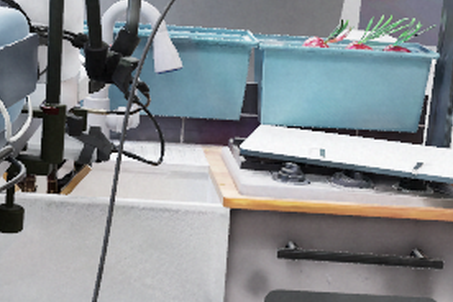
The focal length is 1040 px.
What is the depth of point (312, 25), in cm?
196.8
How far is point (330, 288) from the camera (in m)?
1.309
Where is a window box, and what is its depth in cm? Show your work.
Position in the image: (352, 76)
Opposite edges: (254, 78), (426, 89)
Size in pixels = sqrt((426 - 254)^2 + (89 - 78)^2) = 172 px
Real size: about 24.9 cm
Depth = focal length * real size / size in pixels = 1040 * 24.9 / 172 = 150.6 cm
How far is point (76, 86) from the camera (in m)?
1.280
